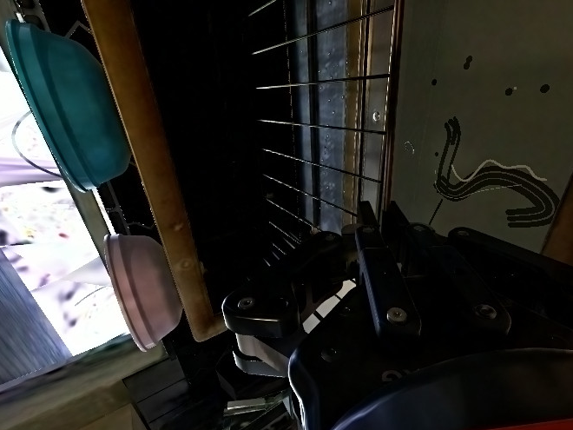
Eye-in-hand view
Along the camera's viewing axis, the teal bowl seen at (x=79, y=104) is 20cm out.
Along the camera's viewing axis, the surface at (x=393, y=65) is 12cm out.
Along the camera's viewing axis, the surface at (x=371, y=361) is 7cm out.
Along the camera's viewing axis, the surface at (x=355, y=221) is 30cm out.
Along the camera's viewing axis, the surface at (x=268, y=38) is 38cm out.
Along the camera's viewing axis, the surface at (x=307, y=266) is 11cm out.
